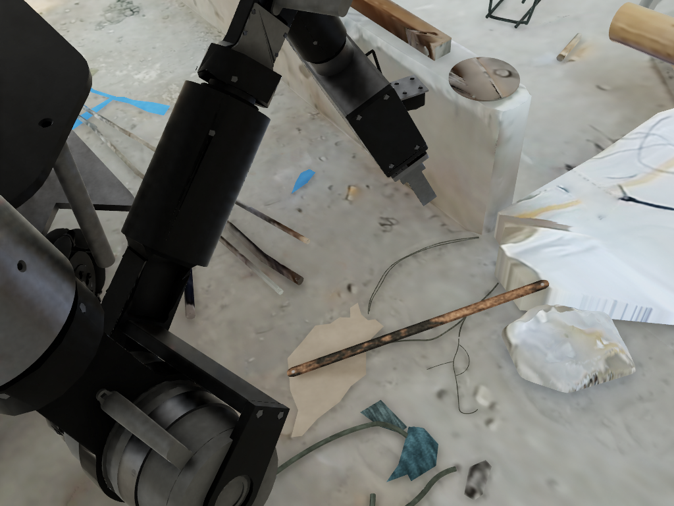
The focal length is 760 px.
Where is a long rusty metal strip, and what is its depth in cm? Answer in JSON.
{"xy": [518, 292], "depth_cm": 84.9}
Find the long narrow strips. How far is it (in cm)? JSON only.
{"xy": [249, 208], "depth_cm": 96.9}
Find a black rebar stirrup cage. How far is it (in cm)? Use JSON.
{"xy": [517, 22], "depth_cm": 125.2}
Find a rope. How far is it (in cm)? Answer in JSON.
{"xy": [423, 459], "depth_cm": 76.9}
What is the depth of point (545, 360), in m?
0.809
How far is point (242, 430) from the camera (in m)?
0.423
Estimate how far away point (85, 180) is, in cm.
88.5
